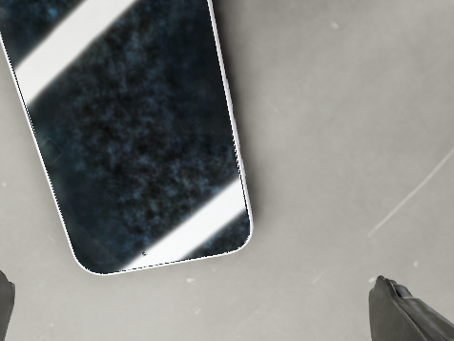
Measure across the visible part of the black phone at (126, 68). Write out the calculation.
Actual size ≈ 7.1 cm
Edges: (17, 90), (220, 50)
Apparent size = sqrt((220 - 17)^2 + (90 - 50)^2) = 207 px
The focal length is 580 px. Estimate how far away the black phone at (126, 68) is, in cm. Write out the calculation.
Depth = focal length * actual size / apparent size = 580 * 7.1 / 207 = 19.9 cm
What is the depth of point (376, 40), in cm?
20.4
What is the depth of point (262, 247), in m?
0.238
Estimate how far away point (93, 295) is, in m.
0.246
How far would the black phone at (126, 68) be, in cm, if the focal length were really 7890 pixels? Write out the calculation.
Depth = focal length * actual size / apparent size = 7890 * 7.1 / 207 = 270.6 cm
